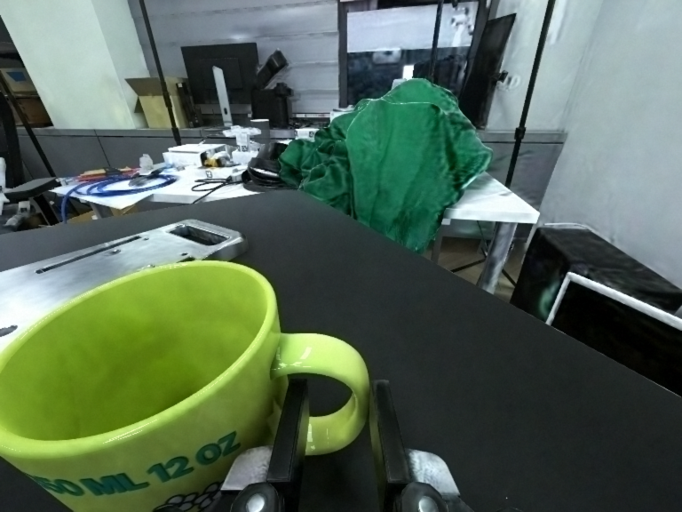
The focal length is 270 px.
Depth ordering question: the surface at (331, 155) in front of the surface at (574, 445) relative to the camera? Write 1 for yes and 0 for no.
0
closer to camera: the green cloth at pixel (392, 136) or the surface at (141, 449)? Use a full sentence.
In the comparison between the green cloth at pixel (392, 136) and the surface at (141, 449), the closer to the camera is the surface at (141, 449).
So how far away from us is the surface at (436, 487) in this picture? Use a full sentence.
The scene depth at the surface at (436, 487) is 71 millimetres.
Range to the surface at (155, 257)? Use a full sentence.
The estimated depth of the surface at (155, 257) from the camera is 291 millimetres.
Give the depth of the surface at (671, 112) relative to the camera. Use a full sentence.
The estimated depth of the surface at (671, 112) from the camera is 892 millimetres.
